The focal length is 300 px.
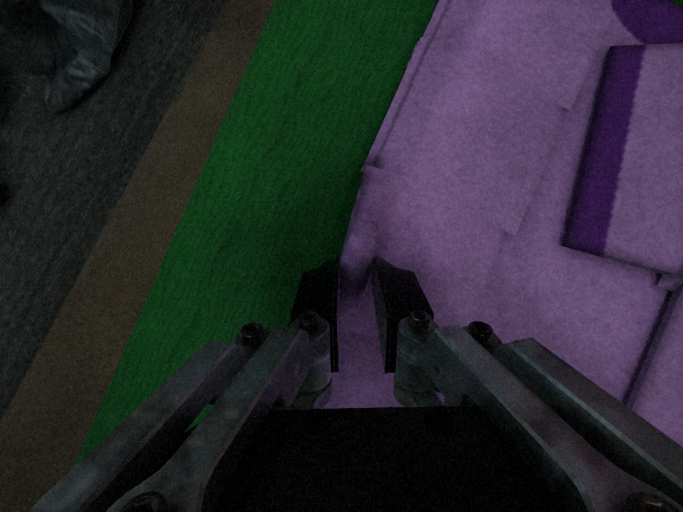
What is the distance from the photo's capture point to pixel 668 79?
5.63 inches

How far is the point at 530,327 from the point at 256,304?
0.150 meters

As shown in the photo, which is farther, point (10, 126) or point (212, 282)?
point (10, 126)

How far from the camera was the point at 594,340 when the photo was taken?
0.144 meters

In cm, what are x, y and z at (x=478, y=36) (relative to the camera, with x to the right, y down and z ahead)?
(7.3, -11.7, 16.0)

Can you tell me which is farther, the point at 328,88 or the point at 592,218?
the point at 328,88

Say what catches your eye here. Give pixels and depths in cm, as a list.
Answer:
- plastic bag (84, 30): 30.9 cm

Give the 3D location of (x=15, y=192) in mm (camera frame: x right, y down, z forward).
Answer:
(-393, -77, 360)

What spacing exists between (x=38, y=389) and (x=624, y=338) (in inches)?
19.51

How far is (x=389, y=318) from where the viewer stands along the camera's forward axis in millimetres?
80

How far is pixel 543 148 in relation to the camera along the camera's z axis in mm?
153

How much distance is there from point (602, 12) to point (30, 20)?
1.536ft

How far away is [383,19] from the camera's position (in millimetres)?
181

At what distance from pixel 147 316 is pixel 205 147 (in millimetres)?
183

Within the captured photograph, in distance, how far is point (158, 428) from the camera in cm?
4.1

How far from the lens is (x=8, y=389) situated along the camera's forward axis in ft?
1.114

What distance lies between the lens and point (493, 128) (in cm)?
15.5

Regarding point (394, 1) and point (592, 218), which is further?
point (394, 1)
